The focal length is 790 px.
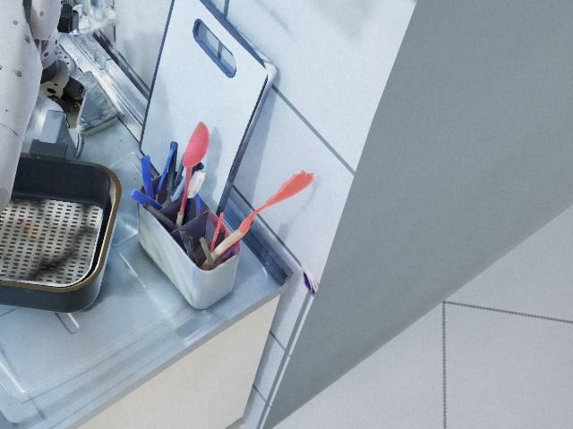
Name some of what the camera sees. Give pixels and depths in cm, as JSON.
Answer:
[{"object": "red serving spoon", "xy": [200, 140], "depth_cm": 113.0}, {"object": "blue utensil", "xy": [158, 206], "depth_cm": 119.6}, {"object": "black utensil", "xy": [170, 173], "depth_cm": 122.1}, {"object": "black air fryer basket", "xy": [62, 297], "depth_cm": 115.0}, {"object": "red utensil", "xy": [295, 186], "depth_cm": 107.9}]

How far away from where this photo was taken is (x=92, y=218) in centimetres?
130.3

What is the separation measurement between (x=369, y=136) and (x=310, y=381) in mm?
1002

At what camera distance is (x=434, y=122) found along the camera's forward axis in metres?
1.106

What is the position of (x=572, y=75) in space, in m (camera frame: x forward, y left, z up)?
(1.380, -0.500, 0.243)

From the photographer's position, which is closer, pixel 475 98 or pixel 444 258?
pixel 475 98

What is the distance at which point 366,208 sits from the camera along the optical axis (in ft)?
3.861

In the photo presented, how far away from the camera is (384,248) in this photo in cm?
138.7

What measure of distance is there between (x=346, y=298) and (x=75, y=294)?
1.743 feet

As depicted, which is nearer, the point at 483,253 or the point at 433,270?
the point at 433,270

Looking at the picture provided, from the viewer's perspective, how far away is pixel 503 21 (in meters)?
1.002

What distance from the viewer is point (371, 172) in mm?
1084

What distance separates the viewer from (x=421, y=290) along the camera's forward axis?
1.929 meters

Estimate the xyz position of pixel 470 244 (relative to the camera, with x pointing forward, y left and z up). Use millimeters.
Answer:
(1895, -441, -72)

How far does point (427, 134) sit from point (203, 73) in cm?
34.1

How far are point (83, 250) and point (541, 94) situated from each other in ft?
2.639

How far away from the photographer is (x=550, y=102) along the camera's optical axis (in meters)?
1.409

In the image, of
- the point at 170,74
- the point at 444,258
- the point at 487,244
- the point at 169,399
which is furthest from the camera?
the point at 487,244
